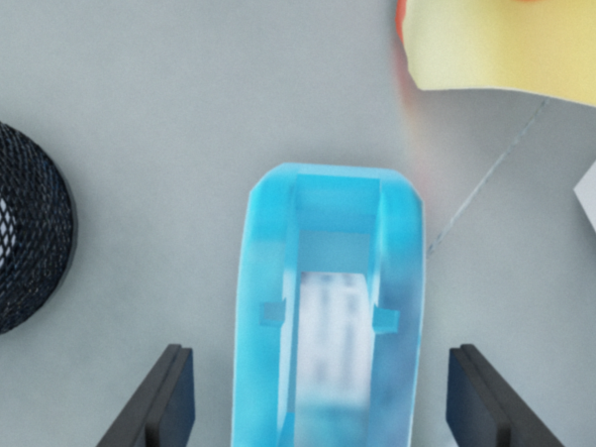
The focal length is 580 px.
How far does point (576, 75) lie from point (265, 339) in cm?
8.8

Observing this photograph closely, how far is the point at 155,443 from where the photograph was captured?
0.125m

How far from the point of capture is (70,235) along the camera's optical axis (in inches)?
7.49

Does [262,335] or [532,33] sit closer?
[532,33]

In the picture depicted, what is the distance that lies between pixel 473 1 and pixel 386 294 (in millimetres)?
70

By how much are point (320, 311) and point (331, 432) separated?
0.026 m

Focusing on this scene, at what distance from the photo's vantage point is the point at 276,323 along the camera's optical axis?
0.146m

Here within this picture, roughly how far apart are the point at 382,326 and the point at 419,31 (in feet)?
0.272

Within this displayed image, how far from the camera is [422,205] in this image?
0.487 feet

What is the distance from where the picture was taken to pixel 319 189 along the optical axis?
157mm

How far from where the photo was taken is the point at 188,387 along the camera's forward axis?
0.158 m

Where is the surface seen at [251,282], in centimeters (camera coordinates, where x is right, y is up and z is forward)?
(-1.1, -1.4, 13.8)

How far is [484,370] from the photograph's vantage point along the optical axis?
148 mm

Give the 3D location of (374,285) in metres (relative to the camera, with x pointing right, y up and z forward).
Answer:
(0.020, -0.016, 0.150)

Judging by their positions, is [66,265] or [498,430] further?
[66,265]

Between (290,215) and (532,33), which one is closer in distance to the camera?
(532,33)

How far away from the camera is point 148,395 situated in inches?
5.30
